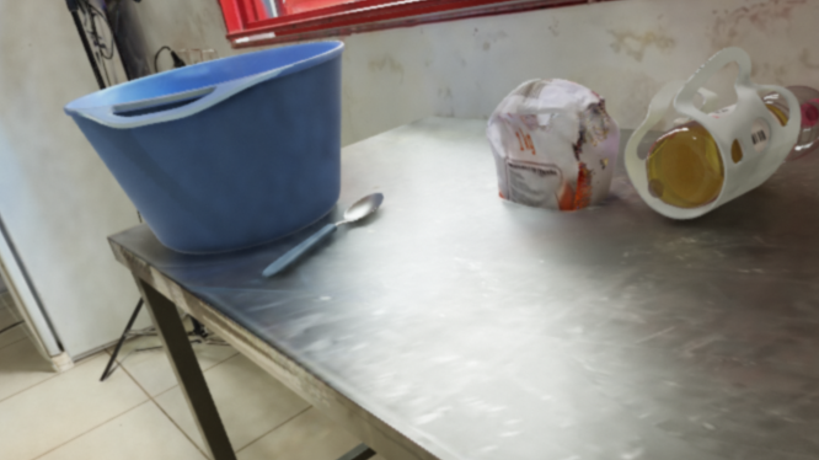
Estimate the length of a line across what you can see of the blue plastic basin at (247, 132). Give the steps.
Actual size: about 25.1 cm
Edge pixels: (115, 179), (341, 129)
Size in pixels = sqrt((341 - 115)^2 + (179 - 129)^2) = 231 px
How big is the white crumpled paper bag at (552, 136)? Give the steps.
Actual size: about 12.6 cm
Edge pixels: (552, 78), (552, 210)
Size in pixels = 210 - 78 = 132 px
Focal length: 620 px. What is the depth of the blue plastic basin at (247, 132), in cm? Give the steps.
Distance from the camera = focal length * actual size / size in pixels = 620 * 25.1 / 231 = 67.4 cm
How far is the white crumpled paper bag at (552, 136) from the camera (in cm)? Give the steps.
Distance from the camera = focal length * actual size / size in pixels = 620 * 12.6 / 132 = 59.2 cm
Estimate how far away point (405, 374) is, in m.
0.430
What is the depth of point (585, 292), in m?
0.482
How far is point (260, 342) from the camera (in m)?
0.514
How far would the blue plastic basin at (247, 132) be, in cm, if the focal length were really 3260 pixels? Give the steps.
Distance from the camera = focal length * actual size / size in pixels = 3260 * 25.1 / 231 = 354.2 cm
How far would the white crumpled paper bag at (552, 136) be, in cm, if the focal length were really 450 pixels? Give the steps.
Distance from the camera = focal length * actual size / size in pixels = 450 * 12.6 / 132 = 43.0 cm
